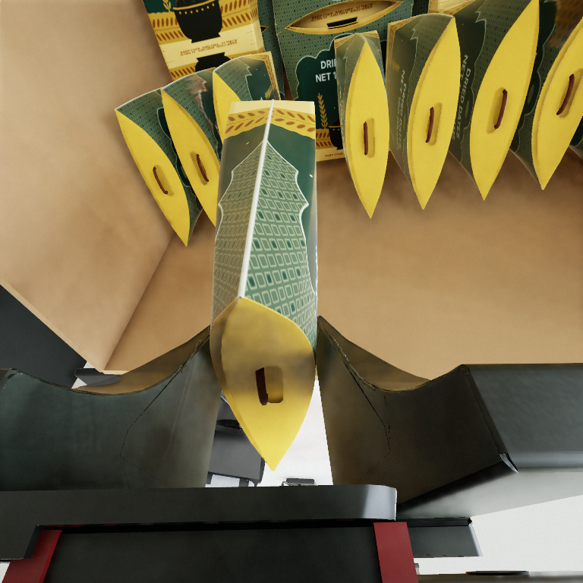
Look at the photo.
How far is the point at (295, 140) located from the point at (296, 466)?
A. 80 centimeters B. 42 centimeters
A
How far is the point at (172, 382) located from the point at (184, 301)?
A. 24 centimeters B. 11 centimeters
A
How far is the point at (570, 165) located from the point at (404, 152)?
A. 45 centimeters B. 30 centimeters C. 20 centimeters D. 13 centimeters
C
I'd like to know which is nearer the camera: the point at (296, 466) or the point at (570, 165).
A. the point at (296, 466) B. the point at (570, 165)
B
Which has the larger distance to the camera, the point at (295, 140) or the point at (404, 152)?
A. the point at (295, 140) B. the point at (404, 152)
B
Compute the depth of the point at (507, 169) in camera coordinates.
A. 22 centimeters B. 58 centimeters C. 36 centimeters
C
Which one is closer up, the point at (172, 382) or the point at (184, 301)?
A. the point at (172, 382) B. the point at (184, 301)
A
